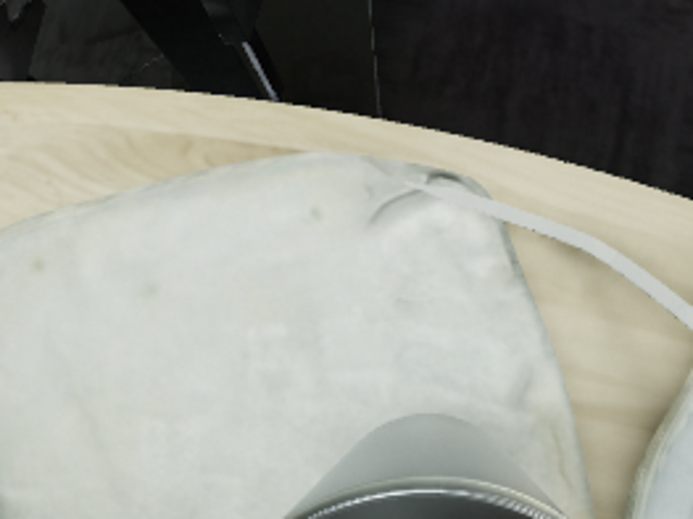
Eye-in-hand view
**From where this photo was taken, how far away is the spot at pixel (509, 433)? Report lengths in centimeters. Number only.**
23.6

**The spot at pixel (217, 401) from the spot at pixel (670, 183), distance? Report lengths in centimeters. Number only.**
111.2

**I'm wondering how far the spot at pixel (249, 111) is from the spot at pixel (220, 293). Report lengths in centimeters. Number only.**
8.6

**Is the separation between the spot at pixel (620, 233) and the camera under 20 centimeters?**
Nope.

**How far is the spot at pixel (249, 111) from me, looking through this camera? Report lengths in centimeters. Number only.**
28.3

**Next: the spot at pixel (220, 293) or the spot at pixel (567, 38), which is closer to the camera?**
spot at pixel (220, 293)

